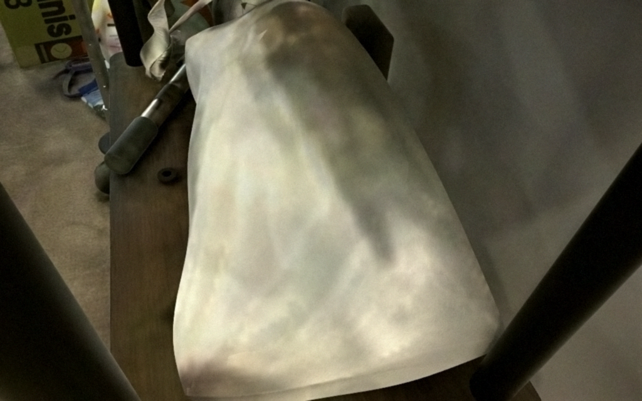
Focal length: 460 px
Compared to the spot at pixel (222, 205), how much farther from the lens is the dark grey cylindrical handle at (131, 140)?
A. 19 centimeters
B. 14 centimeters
B. 14 centimeters
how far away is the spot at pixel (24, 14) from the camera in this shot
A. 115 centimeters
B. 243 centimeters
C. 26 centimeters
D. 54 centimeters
A. 115 centimeters
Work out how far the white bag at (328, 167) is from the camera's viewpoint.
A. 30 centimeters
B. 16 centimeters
A. 30 centimeters
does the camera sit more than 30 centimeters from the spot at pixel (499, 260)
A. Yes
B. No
A. Yes
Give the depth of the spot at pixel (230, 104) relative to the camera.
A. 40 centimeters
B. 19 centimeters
A. 40 centimeters
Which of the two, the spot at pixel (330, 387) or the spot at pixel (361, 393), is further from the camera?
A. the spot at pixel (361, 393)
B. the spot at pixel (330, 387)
A. the spot at pixel (361, 393)
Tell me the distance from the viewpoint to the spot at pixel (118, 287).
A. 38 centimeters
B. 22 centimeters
A. 38 centimeters
